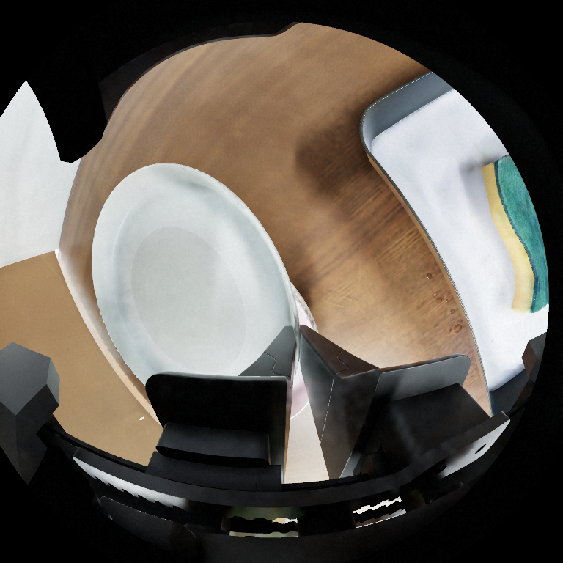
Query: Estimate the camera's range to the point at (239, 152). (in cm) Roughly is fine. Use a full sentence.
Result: The distance between the lens and the point at (239, 152) is 16 cm.
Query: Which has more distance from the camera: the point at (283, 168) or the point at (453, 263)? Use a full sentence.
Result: As for the point at (453, 263) and the point at (283, 168), the farther away is the point at (283, 168).
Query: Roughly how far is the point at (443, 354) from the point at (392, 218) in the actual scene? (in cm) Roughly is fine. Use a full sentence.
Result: The distance separating the point at (443, 354) and the point at (392, 218) is roughly 12 cm.
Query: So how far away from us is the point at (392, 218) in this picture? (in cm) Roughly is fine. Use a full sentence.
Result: The camera sees the point at (392, 218) at a depth of 14 cm.
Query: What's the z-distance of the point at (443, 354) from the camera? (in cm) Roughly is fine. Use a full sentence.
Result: Along the camera's viewing axis, the point at (443, 354) is 15 cm out.
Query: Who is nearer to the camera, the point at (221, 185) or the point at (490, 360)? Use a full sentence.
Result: Comparing the point at (221, 185) and the point at (490, 360), the smaller distance from the camera belongs to the point at (221, 185).
